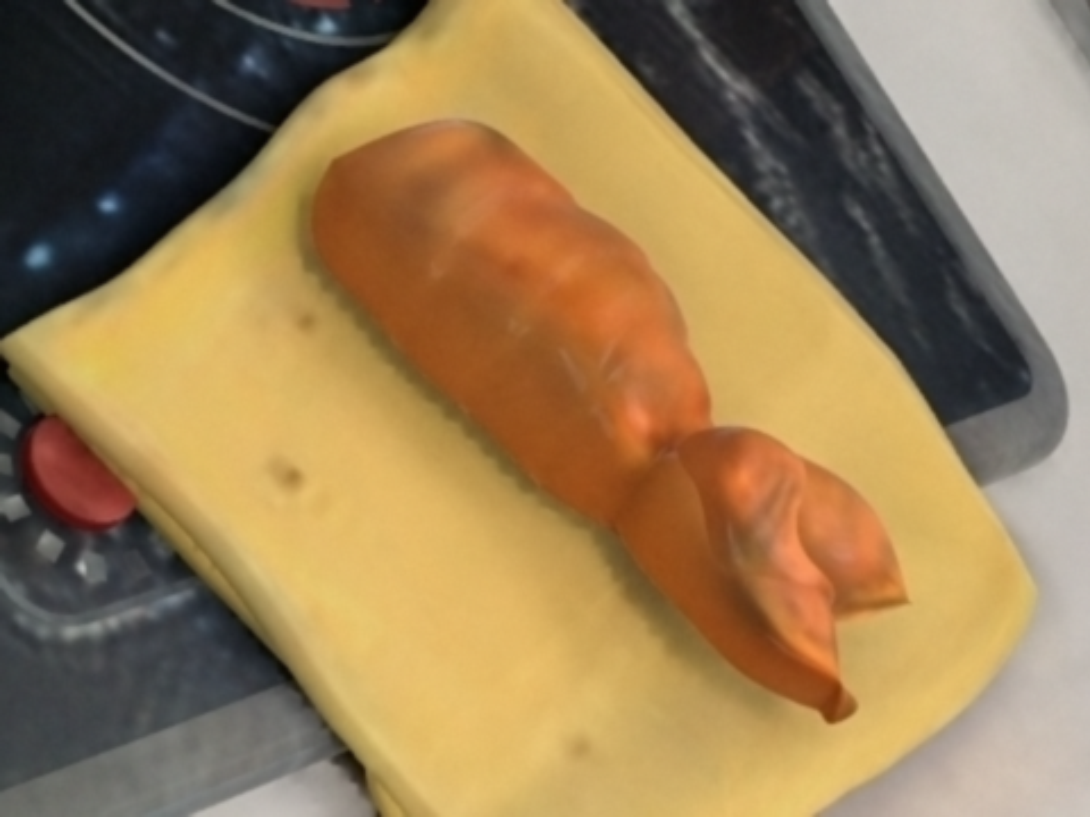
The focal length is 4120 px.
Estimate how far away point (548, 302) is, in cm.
42.4
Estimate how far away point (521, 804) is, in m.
0.409
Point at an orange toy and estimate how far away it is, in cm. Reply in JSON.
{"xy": [546, 341], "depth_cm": 42.2}
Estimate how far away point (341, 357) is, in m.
0.425
